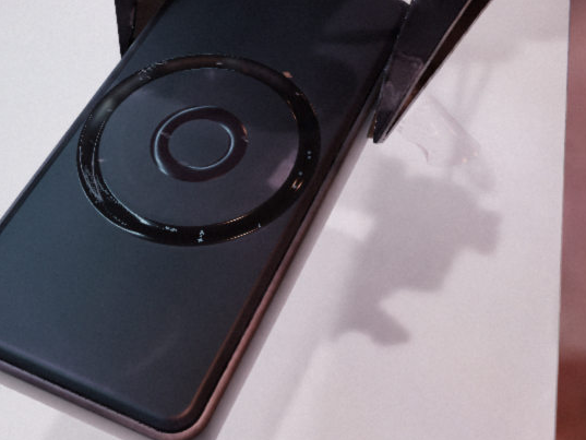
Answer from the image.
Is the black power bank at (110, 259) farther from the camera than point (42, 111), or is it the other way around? Point (42, 111)
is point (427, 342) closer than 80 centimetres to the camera Yes
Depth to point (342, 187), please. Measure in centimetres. Roughly 21.8 centimetres
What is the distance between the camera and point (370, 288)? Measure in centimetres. Roughly 32.9 centimetres
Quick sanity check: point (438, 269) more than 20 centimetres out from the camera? Yes
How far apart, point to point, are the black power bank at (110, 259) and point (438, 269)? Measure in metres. Roughly 0.173 metres
